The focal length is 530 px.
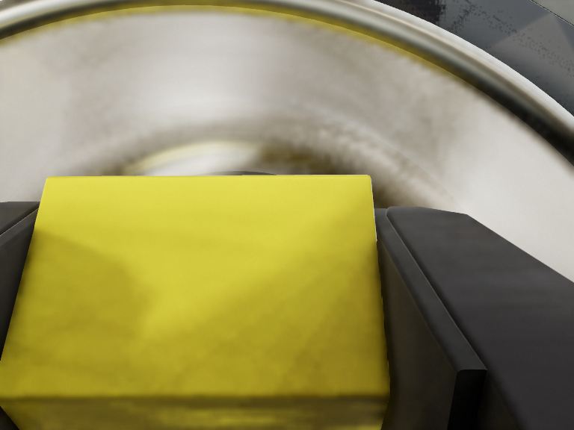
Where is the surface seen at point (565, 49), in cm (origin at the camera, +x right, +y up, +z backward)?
(5.6, 3.3, -10.6)

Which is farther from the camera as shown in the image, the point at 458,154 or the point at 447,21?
the point at 447,21

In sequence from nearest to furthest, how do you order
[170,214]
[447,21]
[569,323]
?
[569,323]
[170,214]
[447,21]

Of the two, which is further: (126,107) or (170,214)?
(126,107)

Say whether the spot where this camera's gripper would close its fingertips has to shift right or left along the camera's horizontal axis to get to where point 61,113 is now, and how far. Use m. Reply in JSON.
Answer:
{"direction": "left", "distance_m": 0.025}

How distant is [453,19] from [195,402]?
0.09m

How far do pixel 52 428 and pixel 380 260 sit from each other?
4.0 centimetres

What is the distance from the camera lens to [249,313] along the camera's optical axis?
0.06 metres

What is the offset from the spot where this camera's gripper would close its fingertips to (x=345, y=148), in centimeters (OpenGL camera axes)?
(2.1, 2.0, -2.8)

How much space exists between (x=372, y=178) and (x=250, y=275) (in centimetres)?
5.3

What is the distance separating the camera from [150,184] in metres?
0.06

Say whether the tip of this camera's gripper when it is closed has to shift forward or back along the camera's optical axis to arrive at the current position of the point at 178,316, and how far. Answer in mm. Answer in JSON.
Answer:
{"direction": "back", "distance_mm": 19}

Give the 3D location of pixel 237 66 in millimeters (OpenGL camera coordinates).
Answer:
(-7, 21, -74)

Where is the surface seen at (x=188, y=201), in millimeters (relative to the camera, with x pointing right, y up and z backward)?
(-11, 2, -61)

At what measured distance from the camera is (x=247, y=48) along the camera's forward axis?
67mm

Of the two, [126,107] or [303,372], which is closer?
[303,372]

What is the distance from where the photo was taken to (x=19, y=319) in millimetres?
55

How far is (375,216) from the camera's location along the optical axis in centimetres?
6.4

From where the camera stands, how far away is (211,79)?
0.264 feet

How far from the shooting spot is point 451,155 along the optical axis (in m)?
0.08

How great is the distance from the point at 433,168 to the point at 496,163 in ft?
0.07

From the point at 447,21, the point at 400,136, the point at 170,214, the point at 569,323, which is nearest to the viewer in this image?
the point at 569,323

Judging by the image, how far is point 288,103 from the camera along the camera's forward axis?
91mm

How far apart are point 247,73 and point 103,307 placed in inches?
1.57

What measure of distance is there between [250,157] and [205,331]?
0.187 ft

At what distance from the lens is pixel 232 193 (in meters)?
0.06

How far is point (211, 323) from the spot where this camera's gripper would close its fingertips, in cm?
2.0
